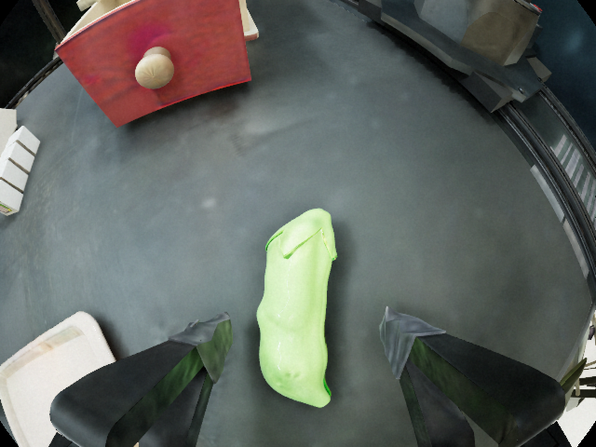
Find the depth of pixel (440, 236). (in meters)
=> 0.130 m
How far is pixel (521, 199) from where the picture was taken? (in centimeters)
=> 14.0 cm
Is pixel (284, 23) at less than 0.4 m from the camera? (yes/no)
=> yes
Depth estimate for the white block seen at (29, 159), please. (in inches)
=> 5.8 in
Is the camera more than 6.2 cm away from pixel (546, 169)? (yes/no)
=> yes
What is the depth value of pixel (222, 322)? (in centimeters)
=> 8.8 cm
